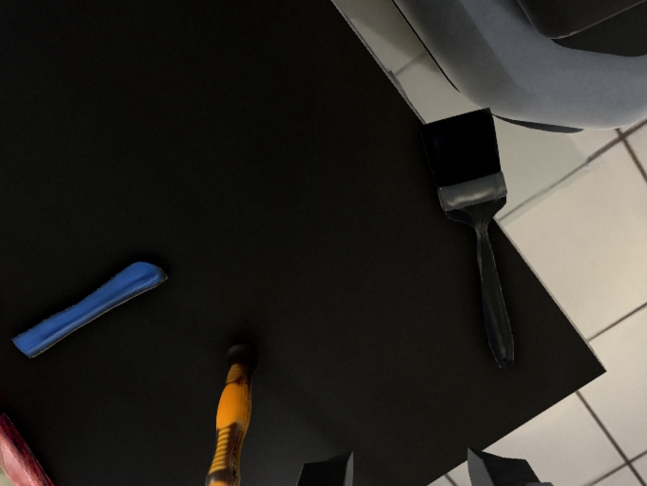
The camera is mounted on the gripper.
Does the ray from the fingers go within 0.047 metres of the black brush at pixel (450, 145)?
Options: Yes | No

No

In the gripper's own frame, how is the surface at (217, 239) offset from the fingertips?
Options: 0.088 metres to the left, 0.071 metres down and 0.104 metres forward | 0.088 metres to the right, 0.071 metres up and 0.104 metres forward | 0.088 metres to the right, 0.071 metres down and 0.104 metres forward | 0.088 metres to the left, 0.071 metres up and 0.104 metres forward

0.088 metres to the left, 0.071 metres up and 0.104 metres forward

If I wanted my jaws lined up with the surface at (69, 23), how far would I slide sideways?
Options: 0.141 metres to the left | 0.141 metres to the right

0.141 metres to the left

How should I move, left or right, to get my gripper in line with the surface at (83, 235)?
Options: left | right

left

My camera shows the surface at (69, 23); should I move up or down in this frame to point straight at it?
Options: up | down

up

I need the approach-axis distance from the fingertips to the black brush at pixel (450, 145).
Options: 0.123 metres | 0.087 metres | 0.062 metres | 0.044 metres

0.087 metres

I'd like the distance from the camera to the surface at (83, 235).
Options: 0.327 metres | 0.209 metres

0.327 metres

